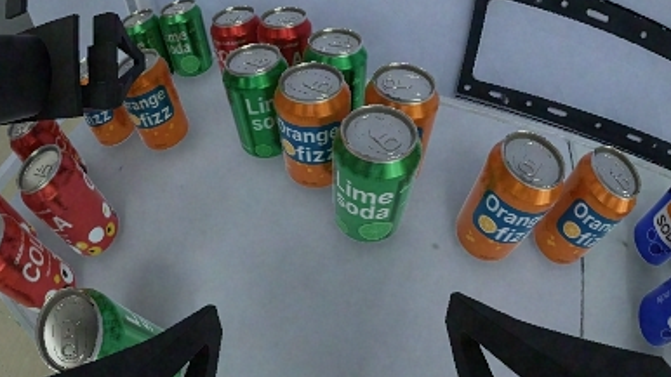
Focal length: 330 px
[request] I'm teleoperating. How do I nudge the gripper in its own frame to get to the green can at [383, 136]? I need it in centimetres. A rough figure will do. Digits only. Positive means left and up and forward.
[reply] (-4, 3, 14)
[request] After a 9 cm push forward along its pointing axis, is the end effector still shy of point [324, 150]? Write 1 for yes and 0 for no.
[reply] 1
[request] Along the gripper frame's vertical axis, how far is point [324, 150] from where the gripper points? I need it in centimetres. A rough figure will do. Digits only. Use signs: + is up.
[reply] 1
